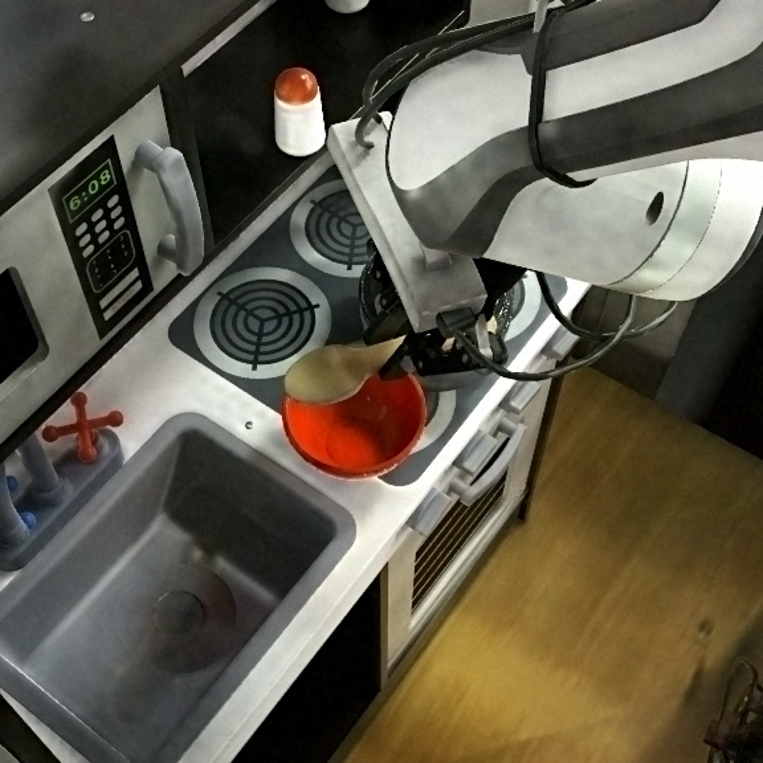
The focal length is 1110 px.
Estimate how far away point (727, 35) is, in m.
0.344
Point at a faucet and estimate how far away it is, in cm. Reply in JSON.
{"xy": [8, 521], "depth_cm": 70.3}
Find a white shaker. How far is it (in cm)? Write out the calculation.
Pixel: (298, 107)
Opposite edges: (296, 67), (301, 156)
Size in the image = √((301 − 296)² + (156 − 67)²) = 89 px
Real size ≈ 6.2 cm
Distance from the camera = focal length × real size / size in the image = 1110 × 6.2 / 89 = 77.3 cm
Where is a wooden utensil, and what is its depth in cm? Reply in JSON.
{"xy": [330, 371], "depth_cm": 77.7}
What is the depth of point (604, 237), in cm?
48.1
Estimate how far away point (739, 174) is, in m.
0.493
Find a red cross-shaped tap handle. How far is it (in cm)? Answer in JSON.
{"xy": [86, 452], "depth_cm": 80.9}
